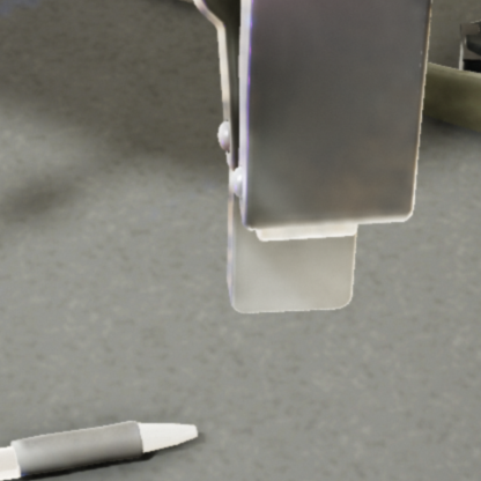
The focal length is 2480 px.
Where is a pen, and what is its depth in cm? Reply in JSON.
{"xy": [49, 457], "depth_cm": 74.8}
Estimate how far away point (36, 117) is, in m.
0.870
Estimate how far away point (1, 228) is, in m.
0.830
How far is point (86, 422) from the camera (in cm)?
77.1
